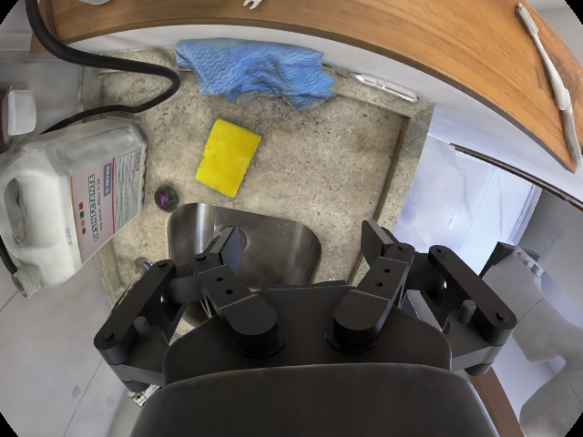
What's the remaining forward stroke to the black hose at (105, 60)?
~4.1 cm
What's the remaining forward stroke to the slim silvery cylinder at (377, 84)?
~20.0 cm
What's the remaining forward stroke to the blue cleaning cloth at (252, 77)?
~19.8 cm
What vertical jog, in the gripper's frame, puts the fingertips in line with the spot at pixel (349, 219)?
down: 8.4 cm
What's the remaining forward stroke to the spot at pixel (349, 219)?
~26.0 cm
